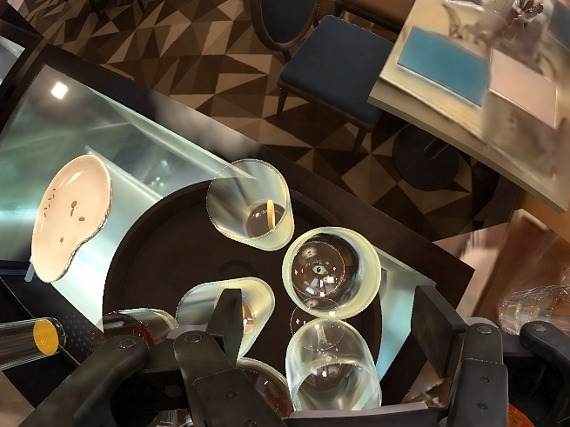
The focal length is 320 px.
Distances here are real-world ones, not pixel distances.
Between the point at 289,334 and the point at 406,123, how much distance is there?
161.0 cm

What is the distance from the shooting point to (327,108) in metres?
1.279

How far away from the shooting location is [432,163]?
62.24 inches

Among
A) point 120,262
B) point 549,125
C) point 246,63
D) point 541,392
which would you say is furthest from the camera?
point 246,63

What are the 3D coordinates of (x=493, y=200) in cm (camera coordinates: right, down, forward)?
(116.0, -8.2, 154.4)

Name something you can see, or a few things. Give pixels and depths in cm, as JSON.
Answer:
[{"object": "stemmed glass", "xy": [331, 262], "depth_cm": 26.8}, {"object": "tall glass", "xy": [248, 191], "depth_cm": 30.9}, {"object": "kidney shaped plate", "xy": [58, 219], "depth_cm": 40.0}]

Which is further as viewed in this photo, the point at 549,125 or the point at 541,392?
the point at 549,125

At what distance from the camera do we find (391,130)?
1674 mm

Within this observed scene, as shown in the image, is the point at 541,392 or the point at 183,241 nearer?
the point at 541,392

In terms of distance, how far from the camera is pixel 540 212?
109.3 centimetres

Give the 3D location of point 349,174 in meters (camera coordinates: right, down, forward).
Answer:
(0.332, -0.203, 1.643)

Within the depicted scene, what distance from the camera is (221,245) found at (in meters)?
0.390

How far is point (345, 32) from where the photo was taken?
1.266m

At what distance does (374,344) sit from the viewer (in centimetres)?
34.3

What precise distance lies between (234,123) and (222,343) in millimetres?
1749

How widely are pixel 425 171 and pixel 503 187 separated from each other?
0.466m

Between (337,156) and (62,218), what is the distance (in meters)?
1.433

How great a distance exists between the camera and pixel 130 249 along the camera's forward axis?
1.269 feet
